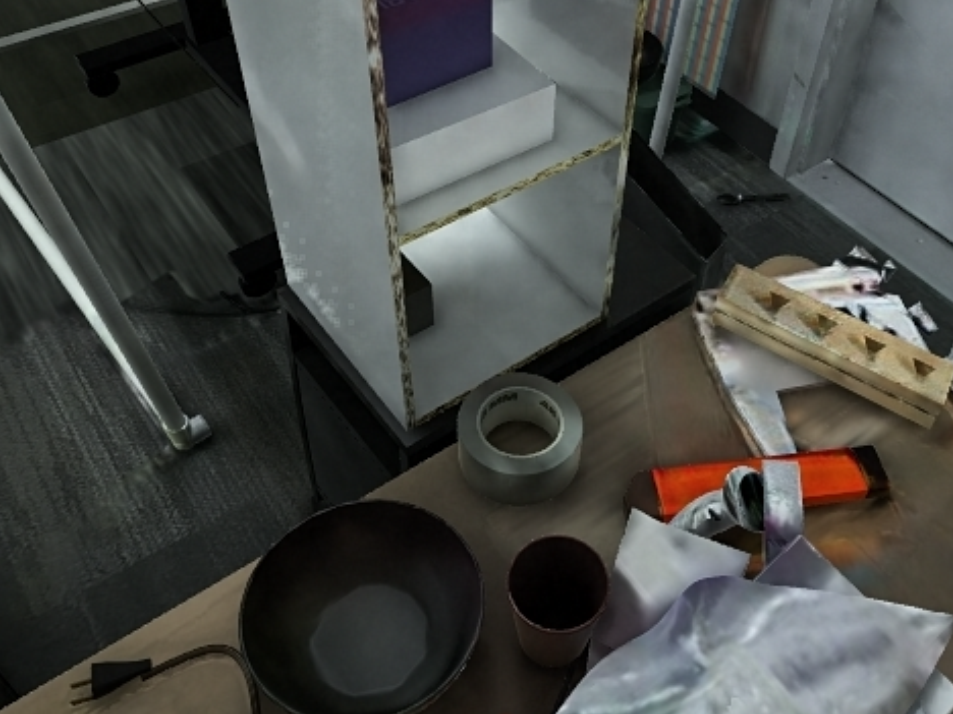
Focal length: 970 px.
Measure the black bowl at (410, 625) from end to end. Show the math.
True size ~ 17.1 cm
Opposite edges: (273, 703), (451, 525)
Size in the image = sqrt((451 - 273)**2 + (703 - 525)**2) = 252 px
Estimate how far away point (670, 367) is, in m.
0.945
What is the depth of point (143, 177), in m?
2.172
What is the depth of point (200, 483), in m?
1.638
